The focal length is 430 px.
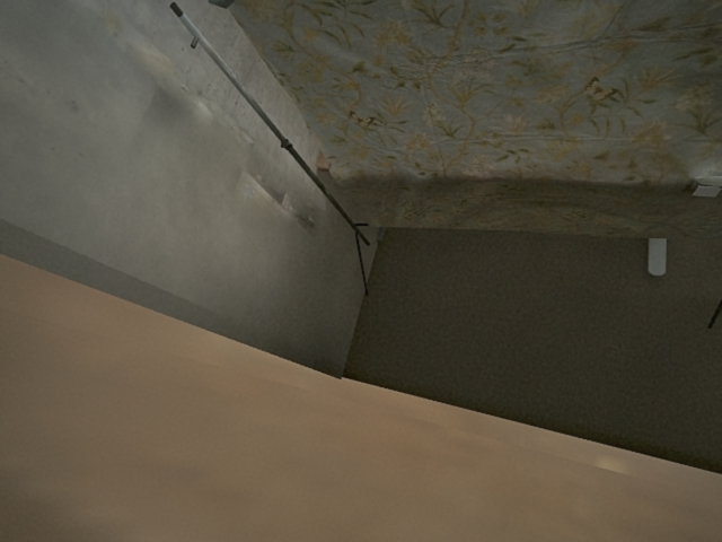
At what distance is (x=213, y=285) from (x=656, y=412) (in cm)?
191.7

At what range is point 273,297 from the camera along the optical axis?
5.615 ft

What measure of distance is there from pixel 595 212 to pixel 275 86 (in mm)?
1282

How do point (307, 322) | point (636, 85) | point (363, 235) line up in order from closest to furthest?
point (636, 85) → point (307, 322) → point (363, 235)

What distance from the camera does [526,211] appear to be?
1782 mm

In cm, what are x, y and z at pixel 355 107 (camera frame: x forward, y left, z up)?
(135.3, 1.6, 51.0)

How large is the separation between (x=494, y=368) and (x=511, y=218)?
77.2 cm

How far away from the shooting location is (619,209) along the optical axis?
62.16 inches

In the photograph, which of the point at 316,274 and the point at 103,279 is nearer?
the point at 103,279

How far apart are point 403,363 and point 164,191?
1548 mm

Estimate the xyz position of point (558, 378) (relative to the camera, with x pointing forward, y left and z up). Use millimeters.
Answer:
(2056, -941, -512)

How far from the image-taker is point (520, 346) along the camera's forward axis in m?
2.163

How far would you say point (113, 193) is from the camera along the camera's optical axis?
3.441 ft

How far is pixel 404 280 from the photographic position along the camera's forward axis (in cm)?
249.2

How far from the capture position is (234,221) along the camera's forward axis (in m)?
1.449

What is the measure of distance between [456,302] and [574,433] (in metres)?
0.821

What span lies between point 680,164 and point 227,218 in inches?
55.48

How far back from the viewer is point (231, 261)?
146.4cm

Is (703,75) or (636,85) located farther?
(636,85)

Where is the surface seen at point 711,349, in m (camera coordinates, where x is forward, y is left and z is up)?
(1.904, -1.543, -0.345)

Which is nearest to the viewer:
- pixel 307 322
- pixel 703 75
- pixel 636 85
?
pixel 703 75

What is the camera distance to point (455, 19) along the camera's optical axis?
1.031 m

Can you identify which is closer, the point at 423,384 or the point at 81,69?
the point at 81,69
